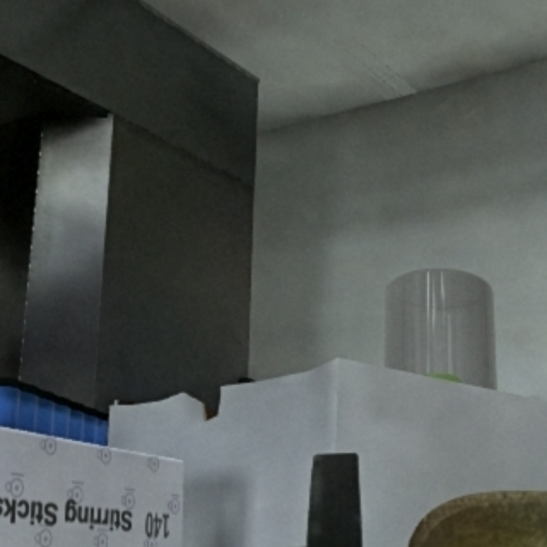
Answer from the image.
Relative to the camera, the spot at x=29, y=135 sits at a depth of 762 mm.
Measured from the camera, the farther of the spot at x=370, y=296 and the spot at x=219, y=506 is the spot at x=370, y=296.
The image puts the spot at x=380, y=4 at a depth of 863 mm.
The straight-line distance between the spot at x=370, y=296 and the spot at x=29, y=135 is 372 mm.
